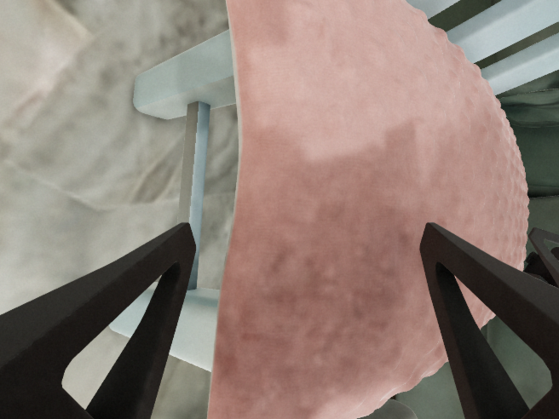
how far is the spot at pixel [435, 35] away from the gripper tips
Approximately 6 in
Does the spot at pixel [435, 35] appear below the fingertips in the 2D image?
No
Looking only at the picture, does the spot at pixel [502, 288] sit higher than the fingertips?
No
